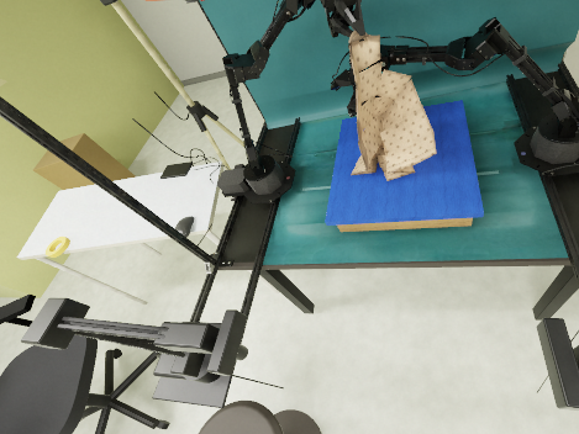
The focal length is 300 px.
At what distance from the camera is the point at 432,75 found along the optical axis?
1.067 meters

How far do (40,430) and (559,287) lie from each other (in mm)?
1974

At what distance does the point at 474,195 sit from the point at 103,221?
1.558m

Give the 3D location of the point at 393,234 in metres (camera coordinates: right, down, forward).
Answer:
(0.322, 0.055, 0.849)

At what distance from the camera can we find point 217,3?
106.3cm

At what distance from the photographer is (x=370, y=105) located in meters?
0.804

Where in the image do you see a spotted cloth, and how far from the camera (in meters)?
(404, 121), 0.791 meters

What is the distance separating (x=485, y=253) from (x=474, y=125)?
1.674 ft

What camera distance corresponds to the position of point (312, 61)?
3.720ft

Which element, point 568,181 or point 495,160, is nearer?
point 568,181

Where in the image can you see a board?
(373, 207)

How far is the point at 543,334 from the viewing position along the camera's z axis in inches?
13.24

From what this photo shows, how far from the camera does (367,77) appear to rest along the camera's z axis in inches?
28.35

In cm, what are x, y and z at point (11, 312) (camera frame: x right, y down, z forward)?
(-110.1, 39.5, 144.1)

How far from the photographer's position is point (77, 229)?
1.583 metres

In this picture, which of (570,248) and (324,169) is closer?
(570,248)

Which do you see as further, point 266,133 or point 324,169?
point 266,133

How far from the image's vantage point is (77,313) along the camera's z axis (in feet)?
2.079

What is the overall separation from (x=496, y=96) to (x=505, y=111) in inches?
3.61
